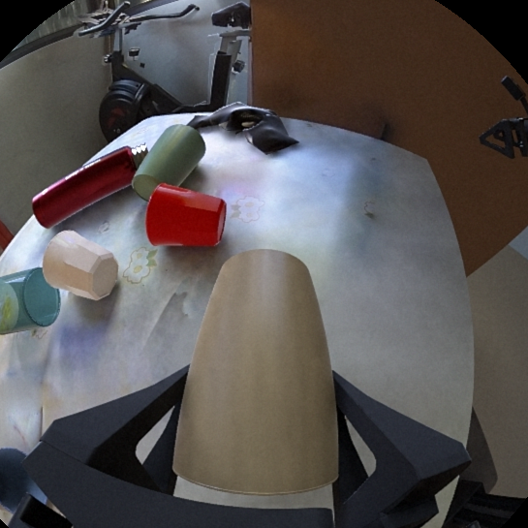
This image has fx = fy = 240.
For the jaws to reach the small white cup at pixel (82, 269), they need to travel 159 mm to the left, 36 mm up and 67 mm forward.
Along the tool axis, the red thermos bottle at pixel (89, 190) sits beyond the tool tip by 185 mm.
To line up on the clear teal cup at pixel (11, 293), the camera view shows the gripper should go up.
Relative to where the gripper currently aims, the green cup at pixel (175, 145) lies 114 mm to the left and 160 mm up.
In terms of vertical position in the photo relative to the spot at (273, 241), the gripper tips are further down.
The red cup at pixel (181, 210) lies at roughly 192 mm from the camera.
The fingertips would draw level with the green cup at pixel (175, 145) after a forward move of 199 mm.
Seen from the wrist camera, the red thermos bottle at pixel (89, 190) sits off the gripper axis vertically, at 120 mm up.
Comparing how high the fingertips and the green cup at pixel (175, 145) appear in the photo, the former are lower.
